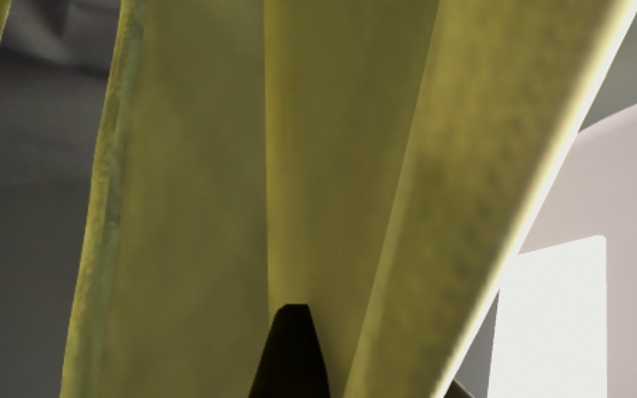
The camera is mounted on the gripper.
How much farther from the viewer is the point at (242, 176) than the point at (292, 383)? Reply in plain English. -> Seen from the camera, the point at (242, 176) lies further off than the point at (292, 383) by about 0.133 m.
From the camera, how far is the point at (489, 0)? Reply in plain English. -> Measured from the camera, the point at (489, 0) is 0.022 m away.
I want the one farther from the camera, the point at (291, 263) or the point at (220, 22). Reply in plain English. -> As for the point at (291, 263) and the point at (220, 22), the farther away is the point at (220, 22).
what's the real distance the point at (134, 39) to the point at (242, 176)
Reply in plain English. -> A straight line from the point at (134, 39) to the point at (242, 176) would be 0.068 m long.
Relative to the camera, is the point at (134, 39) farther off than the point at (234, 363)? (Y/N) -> Y
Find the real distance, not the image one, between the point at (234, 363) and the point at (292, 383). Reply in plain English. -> The Euclidean distance from the point at (234, 363) to the point at (292, 383) measures 0.104 m.
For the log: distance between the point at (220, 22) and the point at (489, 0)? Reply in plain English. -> The vector from the point at (220, 22) to the point at (489, 0) has a length of 0.220 m.
